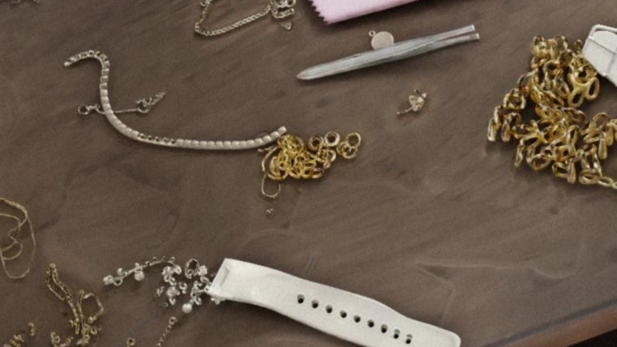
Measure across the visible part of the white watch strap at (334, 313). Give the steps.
Real size ≈ 2.1 cm
Endpoints: (328, 333), (342, 290)
Size in pixels = √((342 - 328)² + (333 - 290)²) = 45 px
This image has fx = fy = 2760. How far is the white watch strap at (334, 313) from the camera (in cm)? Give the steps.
Depth = focal length × real size / size in pixels = 2760 × 2.1 / 45 = 128.8 cm
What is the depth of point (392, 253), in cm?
123.0
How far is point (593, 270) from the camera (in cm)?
120.1
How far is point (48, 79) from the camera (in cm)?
131.7
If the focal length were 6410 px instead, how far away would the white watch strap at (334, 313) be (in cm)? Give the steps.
Depth = focal length × real size / size in pixels = 6410 × 2.1 / 45 = 299.1 cm
